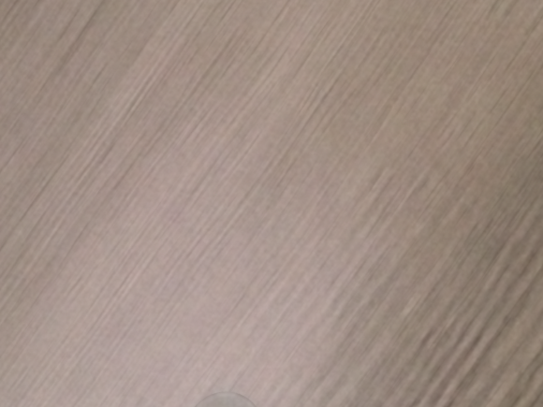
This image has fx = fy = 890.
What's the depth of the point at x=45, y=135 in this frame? around 20.3 cm
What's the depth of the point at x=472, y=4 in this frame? around 19.5 cm
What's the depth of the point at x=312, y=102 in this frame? around 19.7 cm
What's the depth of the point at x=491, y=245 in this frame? around 19.1 cm
